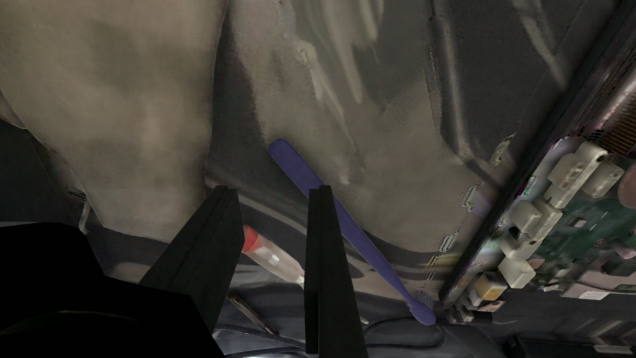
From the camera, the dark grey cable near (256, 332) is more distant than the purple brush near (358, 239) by 0.059 m.
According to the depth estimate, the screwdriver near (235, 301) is 0.204 m from the camera.
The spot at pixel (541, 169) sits 0.132 m from the camera.
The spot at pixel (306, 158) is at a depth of 0.141 m.
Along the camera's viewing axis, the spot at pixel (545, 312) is 0.209 m out.
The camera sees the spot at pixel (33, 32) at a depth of 0.079 m.
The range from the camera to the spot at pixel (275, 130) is 0.132 m.
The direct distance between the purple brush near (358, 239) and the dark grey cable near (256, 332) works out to 0.129 m.
